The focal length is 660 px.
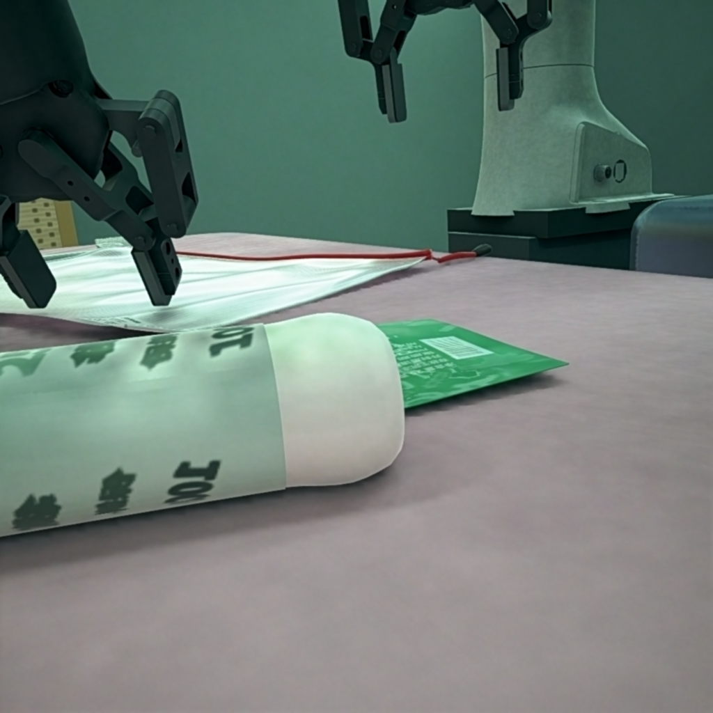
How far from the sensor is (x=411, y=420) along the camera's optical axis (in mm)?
177

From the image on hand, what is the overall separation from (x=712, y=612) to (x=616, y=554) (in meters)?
0.018

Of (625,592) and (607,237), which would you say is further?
(607,237)

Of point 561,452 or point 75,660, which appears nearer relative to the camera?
point 75,660

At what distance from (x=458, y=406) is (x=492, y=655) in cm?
10.0

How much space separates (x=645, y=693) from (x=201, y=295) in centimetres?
34.0

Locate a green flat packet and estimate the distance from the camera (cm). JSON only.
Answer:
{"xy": [454, 366], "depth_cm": 20.6}

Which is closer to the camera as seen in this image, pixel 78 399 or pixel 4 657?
pixel 4 657

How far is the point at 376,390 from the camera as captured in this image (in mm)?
130

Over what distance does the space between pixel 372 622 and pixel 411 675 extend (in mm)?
12

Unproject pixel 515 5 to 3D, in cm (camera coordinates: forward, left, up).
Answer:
(63.1, -15.3, 33.7)

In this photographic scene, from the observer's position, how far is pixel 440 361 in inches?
8.29

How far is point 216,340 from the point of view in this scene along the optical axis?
0.131m

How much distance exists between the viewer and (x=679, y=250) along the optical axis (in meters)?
0.531

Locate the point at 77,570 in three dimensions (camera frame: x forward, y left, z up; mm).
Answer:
(116, 49, -38)

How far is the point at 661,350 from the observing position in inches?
8.88

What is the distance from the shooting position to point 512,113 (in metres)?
0.658

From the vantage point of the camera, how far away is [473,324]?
28.4cm
